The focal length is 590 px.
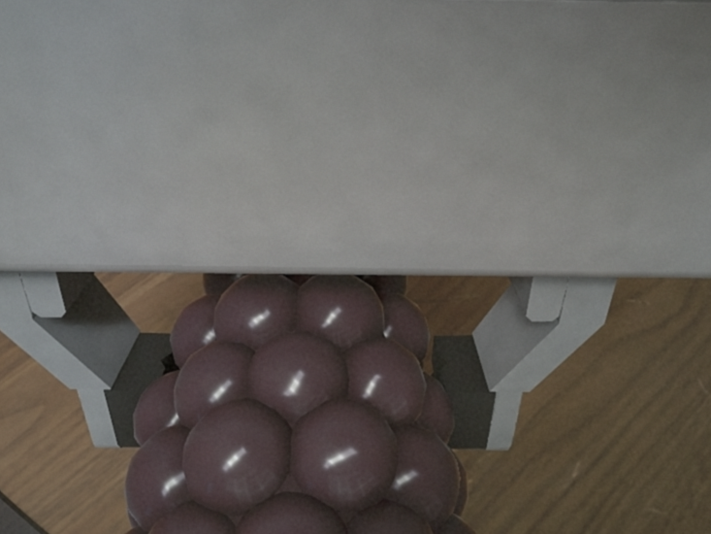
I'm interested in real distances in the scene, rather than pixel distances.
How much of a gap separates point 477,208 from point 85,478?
253mm

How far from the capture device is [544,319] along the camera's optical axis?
0.329ft

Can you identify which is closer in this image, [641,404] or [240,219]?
[240,219]

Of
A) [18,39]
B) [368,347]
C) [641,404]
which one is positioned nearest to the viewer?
[18,39]

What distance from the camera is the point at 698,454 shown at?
279 millimetres

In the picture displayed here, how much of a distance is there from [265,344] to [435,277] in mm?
244

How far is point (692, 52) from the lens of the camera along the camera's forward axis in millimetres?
72

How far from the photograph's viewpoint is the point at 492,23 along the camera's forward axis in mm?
70

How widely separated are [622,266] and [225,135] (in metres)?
0.059

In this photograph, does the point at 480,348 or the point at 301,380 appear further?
the point at 480,348

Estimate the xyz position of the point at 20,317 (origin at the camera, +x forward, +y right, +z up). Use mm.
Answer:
(99, -56, -9)

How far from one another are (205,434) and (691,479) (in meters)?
0.267

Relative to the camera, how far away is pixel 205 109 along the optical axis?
0.074 m

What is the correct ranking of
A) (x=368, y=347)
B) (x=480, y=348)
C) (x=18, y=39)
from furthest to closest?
(x=480, y=348) > (x=368, y=347) > (x=18, y=39)

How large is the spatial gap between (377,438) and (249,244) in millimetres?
34

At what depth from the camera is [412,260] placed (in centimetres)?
8.6

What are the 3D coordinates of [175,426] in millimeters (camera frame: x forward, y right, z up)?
(97, -30, -26)

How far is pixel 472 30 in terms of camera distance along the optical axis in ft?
0.231

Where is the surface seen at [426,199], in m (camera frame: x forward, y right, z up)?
(0.080, 0.010, 0.009)

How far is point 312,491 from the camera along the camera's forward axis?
0.084 m

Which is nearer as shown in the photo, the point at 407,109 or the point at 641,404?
the point at 407,109

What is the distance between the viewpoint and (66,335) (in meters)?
0.105

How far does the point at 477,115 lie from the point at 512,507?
0.765 feet
